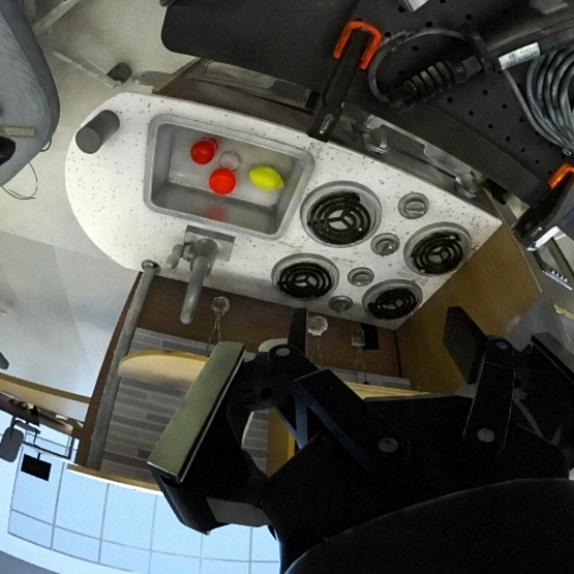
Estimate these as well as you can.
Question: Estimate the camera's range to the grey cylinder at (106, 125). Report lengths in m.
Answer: 0.376

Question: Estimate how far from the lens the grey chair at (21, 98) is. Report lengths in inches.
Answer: 16.5

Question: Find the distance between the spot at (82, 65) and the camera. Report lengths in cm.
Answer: 65.9

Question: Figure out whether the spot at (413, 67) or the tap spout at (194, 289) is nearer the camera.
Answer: spot at (413, 67)

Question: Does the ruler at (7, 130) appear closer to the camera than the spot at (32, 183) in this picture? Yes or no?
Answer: yes

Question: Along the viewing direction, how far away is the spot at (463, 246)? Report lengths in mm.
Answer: 555

